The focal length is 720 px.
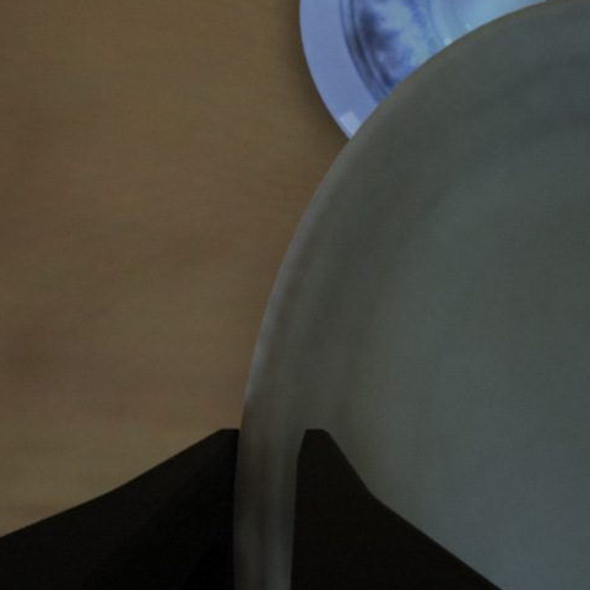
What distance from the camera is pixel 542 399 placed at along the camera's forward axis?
0.136 m

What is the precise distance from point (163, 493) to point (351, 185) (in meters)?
0.059

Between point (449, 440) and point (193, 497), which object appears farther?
point (449, 440)

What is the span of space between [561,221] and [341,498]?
99mm

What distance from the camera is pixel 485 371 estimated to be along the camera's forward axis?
0.436ft

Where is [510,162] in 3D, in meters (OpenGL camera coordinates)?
(0.043, 0.026, -0.140)

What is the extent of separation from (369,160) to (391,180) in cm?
1.1

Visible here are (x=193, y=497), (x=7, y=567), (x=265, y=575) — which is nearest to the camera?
(x=7, y=567)

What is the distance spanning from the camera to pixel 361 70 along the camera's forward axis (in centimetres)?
17.6

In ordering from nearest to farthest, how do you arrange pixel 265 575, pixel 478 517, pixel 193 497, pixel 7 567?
pixel 7 567, pixel 193 497, pixel 265 575, pixel 478 517

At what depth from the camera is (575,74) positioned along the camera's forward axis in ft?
0.466

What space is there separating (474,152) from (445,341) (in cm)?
3.6

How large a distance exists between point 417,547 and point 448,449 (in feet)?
0.250

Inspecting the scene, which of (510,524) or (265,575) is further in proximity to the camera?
(510,524)

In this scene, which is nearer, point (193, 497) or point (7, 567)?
point (7, 567)

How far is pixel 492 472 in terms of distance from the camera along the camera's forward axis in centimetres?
12.9

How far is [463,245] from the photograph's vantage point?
0.135 meters

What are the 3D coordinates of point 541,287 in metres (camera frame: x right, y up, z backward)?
(0.049, 0.001, -0.140)

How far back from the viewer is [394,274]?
0.127 metres

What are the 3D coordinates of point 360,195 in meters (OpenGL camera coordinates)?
(0.011, 0.016, -0.116)

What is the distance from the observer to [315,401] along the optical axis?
0.374 ft

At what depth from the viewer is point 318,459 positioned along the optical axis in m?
0.083
